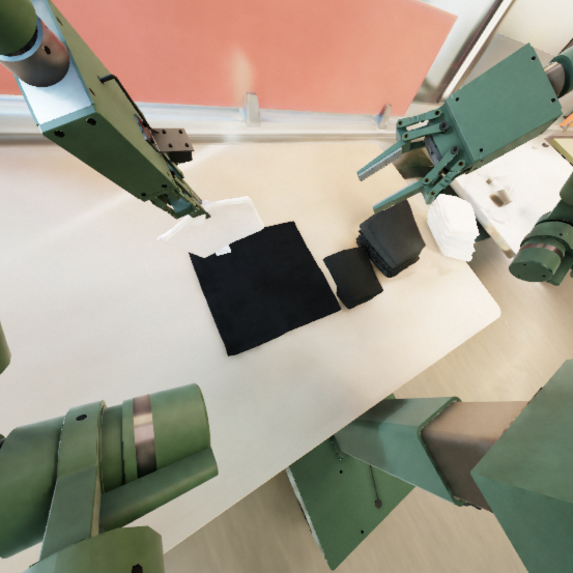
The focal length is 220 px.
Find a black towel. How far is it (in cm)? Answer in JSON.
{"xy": [265, 292], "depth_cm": 56.8}
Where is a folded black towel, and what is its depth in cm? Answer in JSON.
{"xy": [393, 225], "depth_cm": 67.5}
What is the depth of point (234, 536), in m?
0.911
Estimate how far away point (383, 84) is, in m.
0.873
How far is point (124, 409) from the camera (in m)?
0.157
